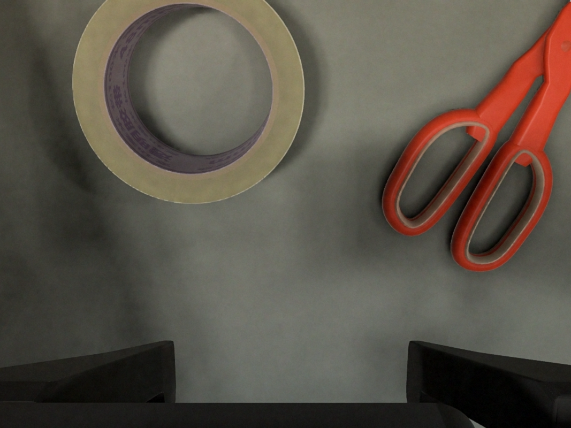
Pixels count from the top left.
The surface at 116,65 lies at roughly 33 centimetres from the camera.
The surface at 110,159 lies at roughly 32 centimetres from the camera.
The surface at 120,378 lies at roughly 11 centimetres from the camera.
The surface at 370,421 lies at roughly 8 centimetres from the camera.
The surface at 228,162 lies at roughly 33 centimetres from the camera.
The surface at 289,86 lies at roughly 31 centimetres from the camera.
